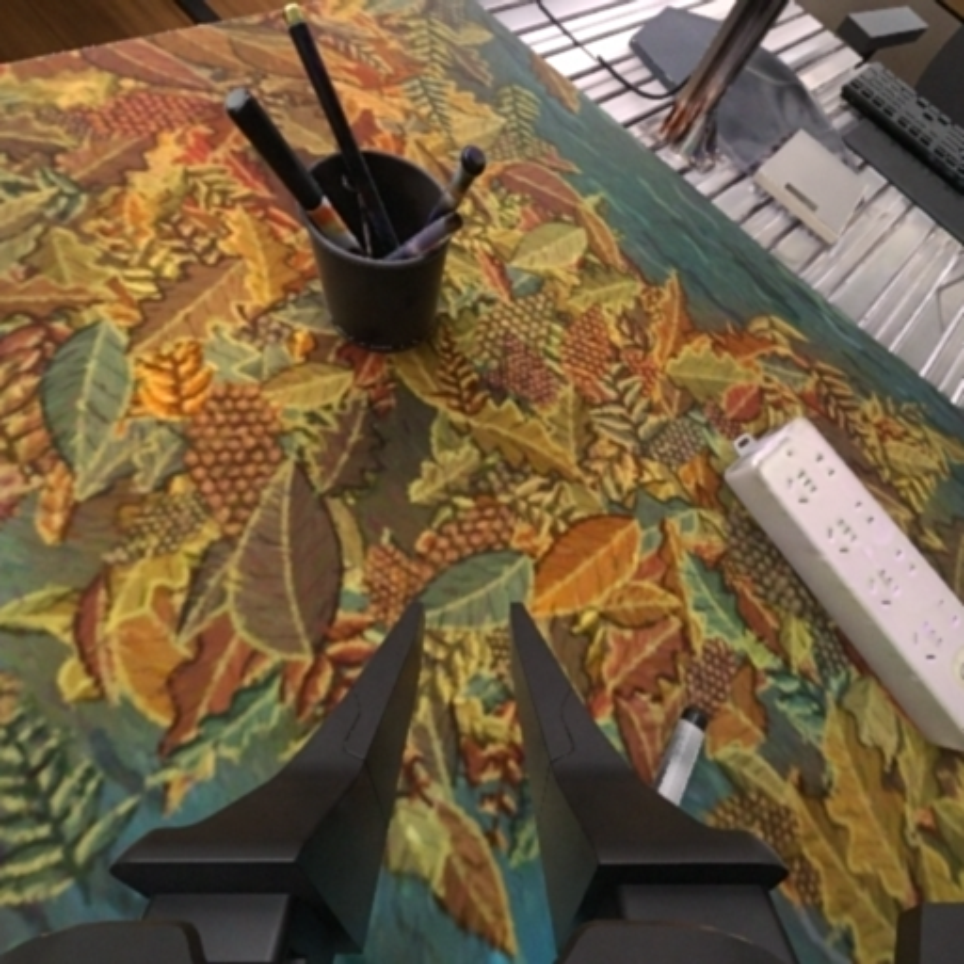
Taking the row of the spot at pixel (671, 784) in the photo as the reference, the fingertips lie above it.
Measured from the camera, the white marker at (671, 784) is 219 mm away.
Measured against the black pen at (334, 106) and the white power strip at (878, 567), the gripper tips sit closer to the black pen.
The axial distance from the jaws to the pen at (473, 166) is 124 mm.
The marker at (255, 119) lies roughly 214 mm from the fingertips.
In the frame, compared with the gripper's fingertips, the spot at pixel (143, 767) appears lower.
